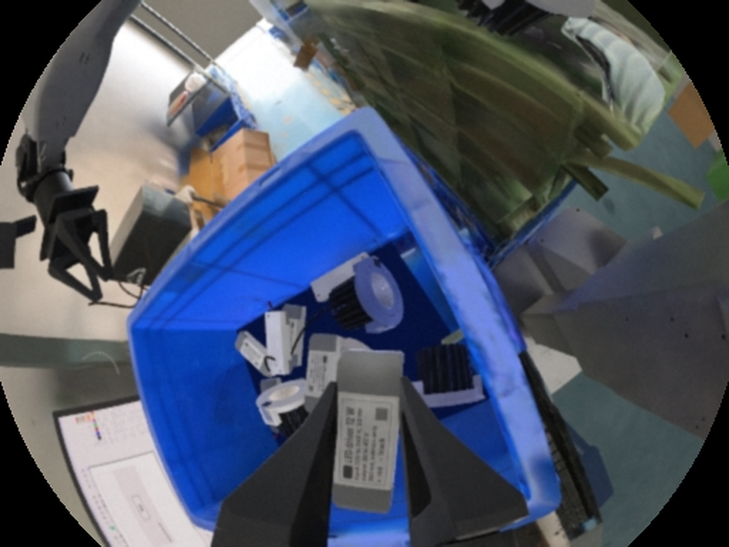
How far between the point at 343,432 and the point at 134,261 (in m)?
0.847

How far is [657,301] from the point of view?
11.9 centimetres

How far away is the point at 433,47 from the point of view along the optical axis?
0.188 meters

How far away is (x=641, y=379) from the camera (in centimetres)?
16.6

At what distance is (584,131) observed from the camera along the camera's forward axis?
0.112m

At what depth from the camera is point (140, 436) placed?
28.2 centimetres

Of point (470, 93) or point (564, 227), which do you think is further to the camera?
point (564, 227)

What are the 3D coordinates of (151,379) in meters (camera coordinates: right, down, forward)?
(-0.272, 0.136, 0.237)

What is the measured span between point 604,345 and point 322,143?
0.415 metres

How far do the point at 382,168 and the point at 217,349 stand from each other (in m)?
0.387

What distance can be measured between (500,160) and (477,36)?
0.136m

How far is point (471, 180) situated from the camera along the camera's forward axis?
0.350m

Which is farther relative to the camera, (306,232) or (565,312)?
(565,312)

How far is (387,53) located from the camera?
0.259m

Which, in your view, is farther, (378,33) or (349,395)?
(378,33)

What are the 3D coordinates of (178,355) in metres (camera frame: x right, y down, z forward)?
(-0.266, 0.117, 0.297)

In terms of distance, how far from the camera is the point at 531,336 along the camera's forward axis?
28.58 inches
